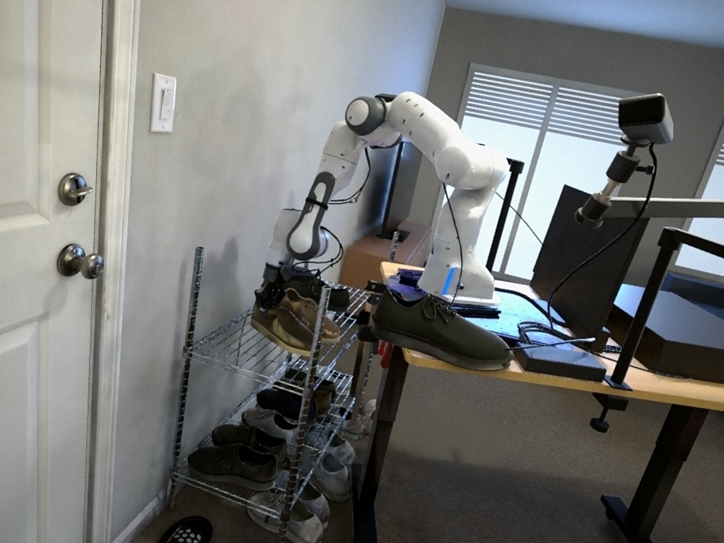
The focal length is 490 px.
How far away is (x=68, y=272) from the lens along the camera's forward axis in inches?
37.27

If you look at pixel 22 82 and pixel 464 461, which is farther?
pixel 464 461

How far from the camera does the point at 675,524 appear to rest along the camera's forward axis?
6.548 feet

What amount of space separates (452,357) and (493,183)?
48.4 cm

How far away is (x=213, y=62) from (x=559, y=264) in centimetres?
113.0

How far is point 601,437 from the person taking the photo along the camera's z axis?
253.8cm

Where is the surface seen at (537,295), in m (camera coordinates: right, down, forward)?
(0.576, 0.078, 1.604)

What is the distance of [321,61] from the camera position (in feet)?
6.434

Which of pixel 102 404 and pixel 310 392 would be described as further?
pixel 310 392

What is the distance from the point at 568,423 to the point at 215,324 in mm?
1972

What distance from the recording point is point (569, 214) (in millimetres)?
1501

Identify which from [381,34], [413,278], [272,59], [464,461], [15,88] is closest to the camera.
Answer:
[15,88]

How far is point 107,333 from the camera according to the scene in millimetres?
1094

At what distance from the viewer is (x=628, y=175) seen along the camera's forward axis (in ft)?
1.989

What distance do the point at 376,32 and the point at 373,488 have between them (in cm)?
224.0

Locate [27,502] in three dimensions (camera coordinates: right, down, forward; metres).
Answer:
(-0.691, 0.476, 1.010)

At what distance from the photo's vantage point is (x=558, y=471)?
7.178 feet
